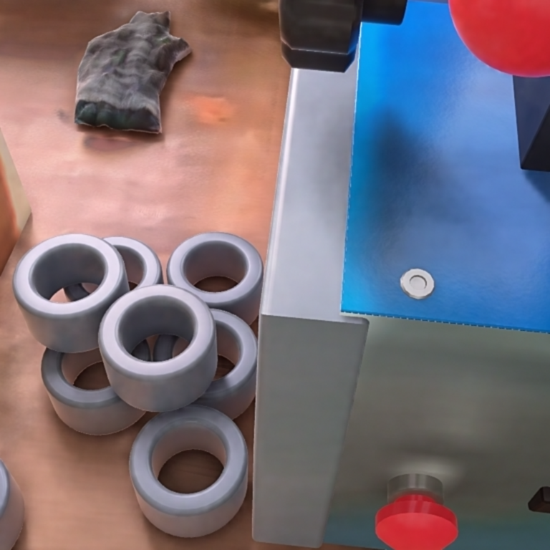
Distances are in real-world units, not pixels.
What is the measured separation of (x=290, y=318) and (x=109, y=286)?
17.6 centimetres

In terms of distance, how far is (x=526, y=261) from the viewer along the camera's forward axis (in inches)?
9.68

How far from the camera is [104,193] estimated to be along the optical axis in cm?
52.7

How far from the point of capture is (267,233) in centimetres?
50.8

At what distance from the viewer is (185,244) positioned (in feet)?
1.481

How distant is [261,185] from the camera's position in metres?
0.539

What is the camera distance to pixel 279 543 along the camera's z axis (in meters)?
0.373

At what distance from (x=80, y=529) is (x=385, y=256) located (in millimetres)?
238

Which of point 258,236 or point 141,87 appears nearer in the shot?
point 258,236

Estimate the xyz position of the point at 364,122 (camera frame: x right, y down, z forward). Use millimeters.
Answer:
(35, -60, 276)

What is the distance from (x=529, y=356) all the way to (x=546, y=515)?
119 millimetres

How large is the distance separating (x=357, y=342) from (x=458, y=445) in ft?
0.247

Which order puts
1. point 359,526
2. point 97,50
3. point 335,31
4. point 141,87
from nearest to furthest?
point 335,31 < point 359,526 < point 141,87 < point 97,50

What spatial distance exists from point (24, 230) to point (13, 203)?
0.026 metres

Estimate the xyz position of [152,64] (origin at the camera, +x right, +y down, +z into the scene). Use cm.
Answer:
(-10.2, -17.7, 59.3)

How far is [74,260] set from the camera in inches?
16.13

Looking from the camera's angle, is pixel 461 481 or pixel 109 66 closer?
pixel 461 481

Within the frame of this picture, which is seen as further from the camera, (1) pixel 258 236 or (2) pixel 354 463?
(1) pixel 258 236

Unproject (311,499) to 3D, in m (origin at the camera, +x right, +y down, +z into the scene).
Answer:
(0.017, 0.103, 0.325)

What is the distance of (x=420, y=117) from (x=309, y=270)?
8.3 cm

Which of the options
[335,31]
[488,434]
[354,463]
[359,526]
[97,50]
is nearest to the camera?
[335,31]

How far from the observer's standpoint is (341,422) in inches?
10.81

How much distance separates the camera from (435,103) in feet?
0.927
